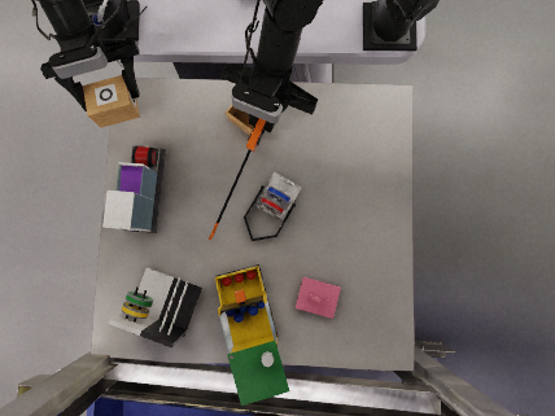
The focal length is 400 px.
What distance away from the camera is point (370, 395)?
69.2cm

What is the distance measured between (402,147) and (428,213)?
0.88m

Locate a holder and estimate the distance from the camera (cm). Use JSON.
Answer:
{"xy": [131, 205], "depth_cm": 64.1}

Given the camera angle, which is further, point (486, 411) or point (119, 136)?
point (119, 136)

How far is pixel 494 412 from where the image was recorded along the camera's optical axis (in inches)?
22.65

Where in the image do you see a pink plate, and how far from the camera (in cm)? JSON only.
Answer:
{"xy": [322, 300], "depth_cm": 71.6}

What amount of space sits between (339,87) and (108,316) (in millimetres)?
629

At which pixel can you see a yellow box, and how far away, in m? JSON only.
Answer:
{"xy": [257, 338], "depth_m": 0.710}

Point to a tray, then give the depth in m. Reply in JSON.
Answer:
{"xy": [280, 180], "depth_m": 0.771}

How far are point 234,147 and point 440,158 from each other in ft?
3.62

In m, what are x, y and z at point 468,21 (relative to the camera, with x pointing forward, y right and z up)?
(1.665, 0.779, 0.763)

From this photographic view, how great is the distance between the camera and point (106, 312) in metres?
0.75

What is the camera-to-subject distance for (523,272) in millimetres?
1578

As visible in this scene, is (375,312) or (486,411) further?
(375,312)

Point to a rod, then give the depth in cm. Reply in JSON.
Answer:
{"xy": [252, 147], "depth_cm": 69.4}

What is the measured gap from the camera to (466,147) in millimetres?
1617

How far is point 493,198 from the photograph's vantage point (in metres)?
1.60

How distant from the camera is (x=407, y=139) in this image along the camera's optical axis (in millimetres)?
792

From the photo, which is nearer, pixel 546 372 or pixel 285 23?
pixel 285 23

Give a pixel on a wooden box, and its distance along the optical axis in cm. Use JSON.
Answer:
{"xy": [104, 101], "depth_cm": 67.7}

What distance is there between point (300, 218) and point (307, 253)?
2.67 inches

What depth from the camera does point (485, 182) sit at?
1.61 m

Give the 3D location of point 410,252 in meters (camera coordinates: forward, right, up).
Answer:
(0.772, 0.249, -0.082)
